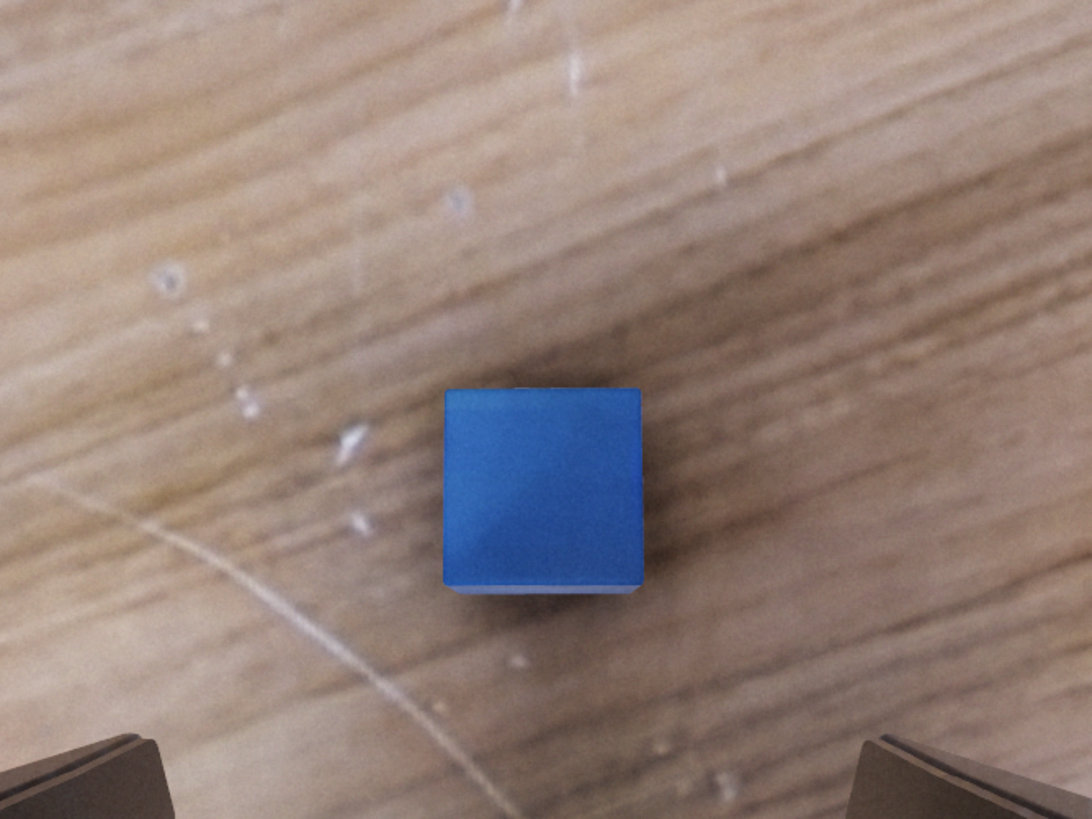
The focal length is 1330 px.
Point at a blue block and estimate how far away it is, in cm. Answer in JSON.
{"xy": [576, 515], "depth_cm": 16.9}
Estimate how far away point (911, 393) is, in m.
0.20
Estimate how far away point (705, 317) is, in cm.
19.9
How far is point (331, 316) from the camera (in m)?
0.20
